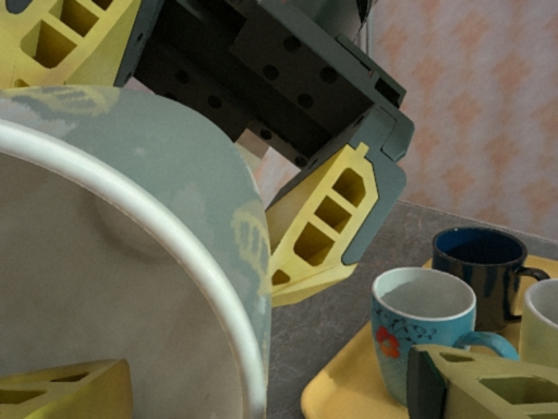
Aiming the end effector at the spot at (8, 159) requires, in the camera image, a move up.
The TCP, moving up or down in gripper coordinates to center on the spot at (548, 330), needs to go 11.7 cm down.
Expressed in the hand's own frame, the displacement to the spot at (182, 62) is 3.6 cm left, 6.2 cm up and 10.8 cm forward.
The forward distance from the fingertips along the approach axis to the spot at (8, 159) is 3.1 cm.
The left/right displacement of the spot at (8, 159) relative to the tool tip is 6.6 cm left.
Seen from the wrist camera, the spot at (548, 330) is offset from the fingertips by 19.2 cm right.
